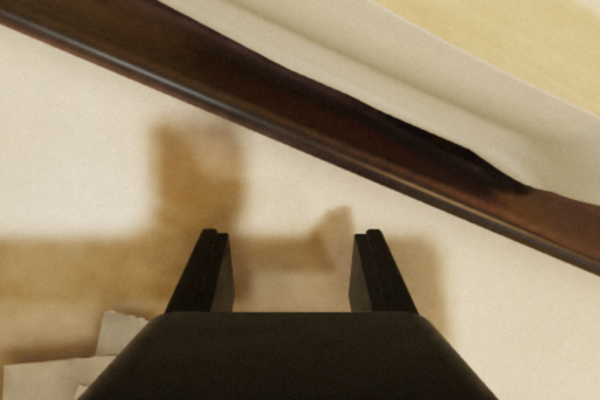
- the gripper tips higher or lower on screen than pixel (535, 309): higher
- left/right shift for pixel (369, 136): 2cm to the right
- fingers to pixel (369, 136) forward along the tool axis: 2cm
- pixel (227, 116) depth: 11cm
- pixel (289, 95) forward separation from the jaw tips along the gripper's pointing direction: 3cm
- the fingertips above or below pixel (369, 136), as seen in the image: below
